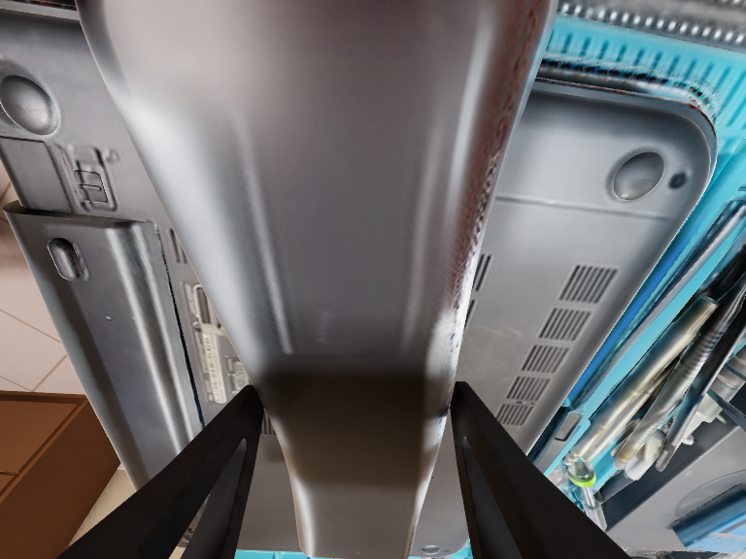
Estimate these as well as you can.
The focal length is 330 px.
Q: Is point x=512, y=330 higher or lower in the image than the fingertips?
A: higher
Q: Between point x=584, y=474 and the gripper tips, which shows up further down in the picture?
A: point x=584, y=474
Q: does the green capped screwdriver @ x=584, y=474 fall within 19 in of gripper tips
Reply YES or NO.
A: YES
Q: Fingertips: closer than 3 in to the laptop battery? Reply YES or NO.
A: NO
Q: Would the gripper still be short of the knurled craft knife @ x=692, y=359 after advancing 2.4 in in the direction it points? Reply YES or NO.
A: NO
